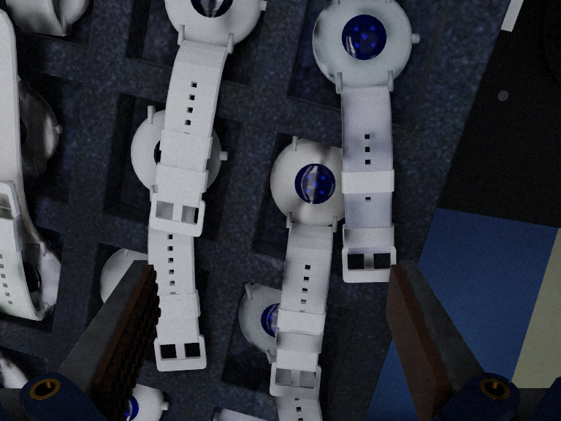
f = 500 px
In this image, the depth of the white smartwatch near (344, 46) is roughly 22.5 centimetres.
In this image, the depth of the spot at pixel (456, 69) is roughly 21.7 centimetres.
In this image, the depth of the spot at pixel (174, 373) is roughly 26.9 centimetres.
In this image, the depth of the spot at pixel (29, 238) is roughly 25.9 centimetres.
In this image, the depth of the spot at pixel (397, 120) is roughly 24.7 centimetres.
